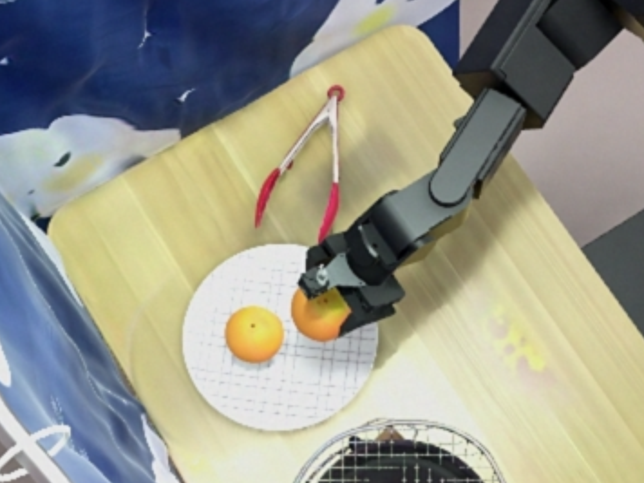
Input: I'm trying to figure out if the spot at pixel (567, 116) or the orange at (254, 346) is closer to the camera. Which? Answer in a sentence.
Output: Out of the spot at pixel (567, 116) and the orange at (254, 346), closest to the camera is the orange at (254, 346).
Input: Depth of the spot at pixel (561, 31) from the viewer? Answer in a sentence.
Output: The spot at pixel (561, 31) has a depth from the camera of 5.1 feet.
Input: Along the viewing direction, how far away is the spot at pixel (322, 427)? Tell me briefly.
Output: The depth of the spot at pixel (322, 427) is 5.6 feet.
